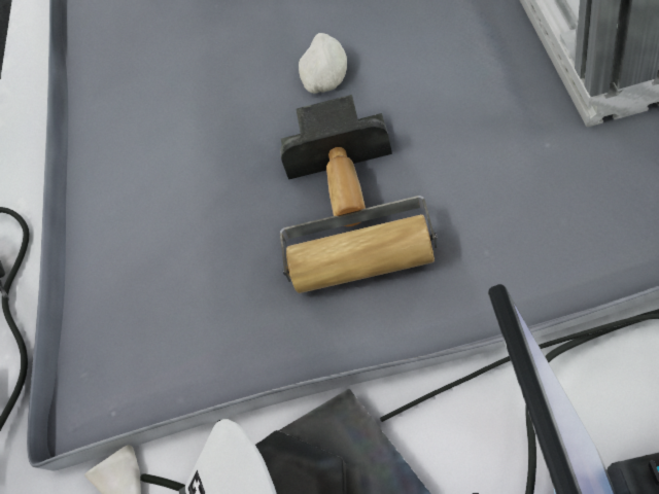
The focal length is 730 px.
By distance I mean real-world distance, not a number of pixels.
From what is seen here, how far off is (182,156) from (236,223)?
0.111 meters

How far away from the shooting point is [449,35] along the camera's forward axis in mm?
751

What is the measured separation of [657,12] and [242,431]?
1.422 feet

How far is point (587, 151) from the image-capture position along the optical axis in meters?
0.635

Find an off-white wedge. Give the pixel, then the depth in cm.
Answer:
[115,475], 54.8 cm

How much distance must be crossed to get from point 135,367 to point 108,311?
0.067m

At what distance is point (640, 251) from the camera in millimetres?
571

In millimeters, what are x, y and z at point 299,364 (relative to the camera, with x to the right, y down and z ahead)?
(-24, 93, 578)

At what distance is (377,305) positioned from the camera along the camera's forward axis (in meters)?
0.593

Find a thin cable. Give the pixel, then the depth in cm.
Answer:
[464,380], 54.2 cm

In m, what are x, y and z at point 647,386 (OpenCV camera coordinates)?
(0.223, 0.098, 0.516)

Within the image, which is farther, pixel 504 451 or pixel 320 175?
pixel 320 175

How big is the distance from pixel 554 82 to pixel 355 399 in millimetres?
359

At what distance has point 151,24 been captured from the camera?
86.7 cm

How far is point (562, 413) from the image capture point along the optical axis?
0.967 ft

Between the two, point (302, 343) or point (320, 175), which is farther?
point (320, 175)

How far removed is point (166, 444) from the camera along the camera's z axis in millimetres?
567

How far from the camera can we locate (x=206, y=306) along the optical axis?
2.058ft

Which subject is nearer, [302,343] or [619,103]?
[302,343]
